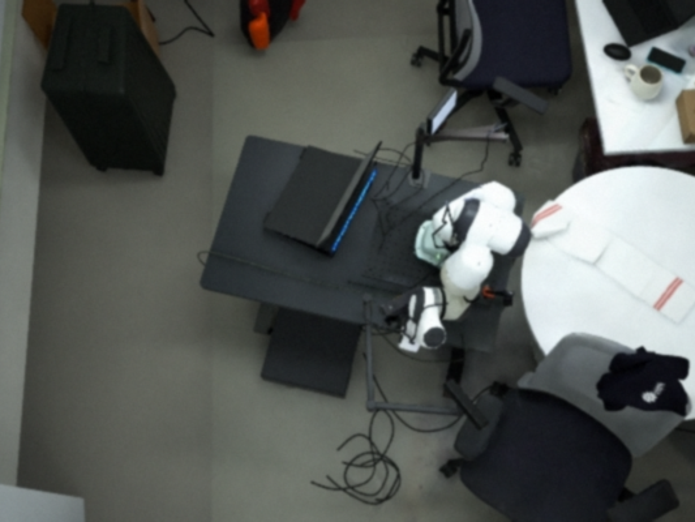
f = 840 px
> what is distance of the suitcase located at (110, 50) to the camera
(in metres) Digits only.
3.36
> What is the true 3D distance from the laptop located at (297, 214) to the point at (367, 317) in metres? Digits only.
0.47
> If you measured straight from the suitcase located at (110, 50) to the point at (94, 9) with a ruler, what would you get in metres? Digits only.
0.21
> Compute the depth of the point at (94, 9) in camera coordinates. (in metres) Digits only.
3.42
